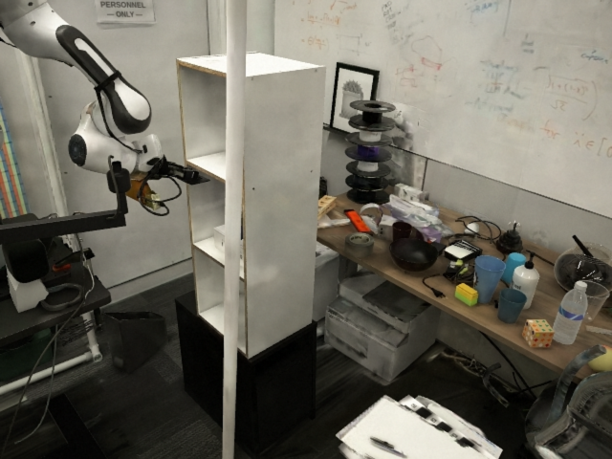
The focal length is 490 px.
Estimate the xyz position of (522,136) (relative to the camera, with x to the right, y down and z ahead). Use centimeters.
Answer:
(81.8, -35.2, 185.3)

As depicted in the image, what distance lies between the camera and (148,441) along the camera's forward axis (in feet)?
6.235

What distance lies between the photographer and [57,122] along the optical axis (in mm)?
2252

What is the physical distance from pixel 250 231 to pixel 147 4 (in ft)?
5.004

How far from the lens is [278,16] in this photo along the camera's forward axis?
8.695ft

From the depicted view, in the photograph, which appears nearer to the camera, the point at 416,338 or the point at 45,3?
the point at 45,3

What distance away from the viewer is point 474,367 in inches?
91.41

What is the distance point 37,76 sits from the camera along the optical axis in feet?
6.573

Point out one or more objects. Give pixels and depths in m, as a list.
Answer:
- black bowl (410, 257): 1.794 m
- filament spool (374, 134): 2.090 m

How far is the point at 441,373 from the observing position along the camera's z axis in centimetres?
228.0

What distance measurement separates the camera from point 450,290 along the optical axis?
1628 mm

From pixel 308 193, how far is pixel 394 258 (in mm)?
403

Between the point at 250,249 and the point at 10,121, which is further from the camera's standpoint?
the point at 10,121

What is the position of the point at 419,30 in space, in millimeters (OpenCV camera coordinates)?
(473, -831, 2045)

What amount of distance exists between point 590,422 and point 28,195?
7.364 feet

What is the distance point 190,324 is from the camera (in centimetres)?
187.4

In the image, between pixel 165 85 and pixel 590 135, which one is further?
pixel 165 85

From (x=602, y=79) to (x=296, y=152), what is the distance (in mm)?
1045
